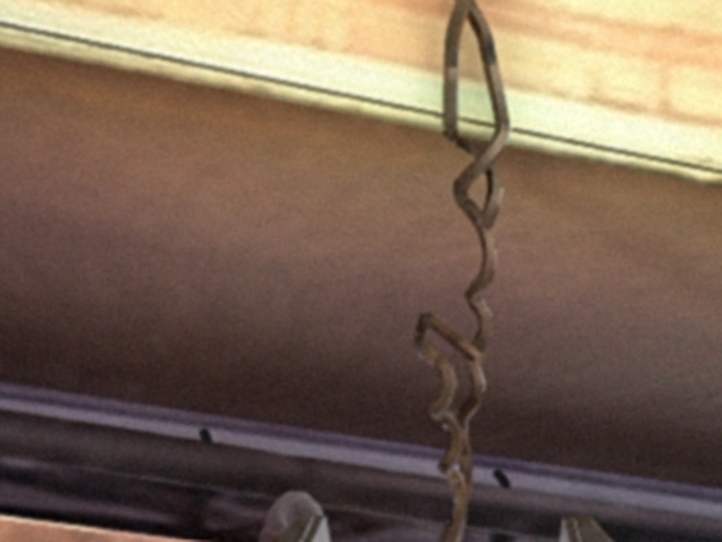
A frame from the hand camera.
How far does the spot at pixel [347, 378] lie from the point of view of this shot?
Its depth is about 408 mm.

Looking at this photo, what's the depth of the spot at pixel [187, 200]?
I'd estimate 211 mm.

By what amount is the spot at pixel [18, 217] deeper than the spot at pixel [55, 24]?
90 mm behind.

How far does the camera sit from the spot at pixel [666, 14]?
It's about 165 mm away.

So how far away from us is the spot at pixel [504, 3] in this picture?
162 mm.

